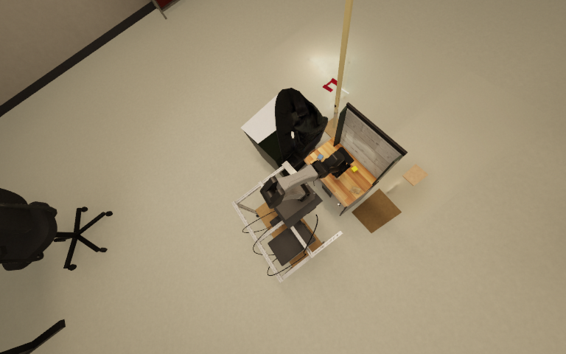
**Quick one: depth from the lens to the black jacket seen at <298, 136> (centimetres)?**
128.7 cm

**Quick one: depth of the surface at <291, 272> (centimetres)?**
101.6 cm

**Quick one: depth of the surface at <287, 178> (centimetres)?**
79.1 cm

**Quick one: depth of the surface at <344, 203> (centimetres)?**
108.9 cm

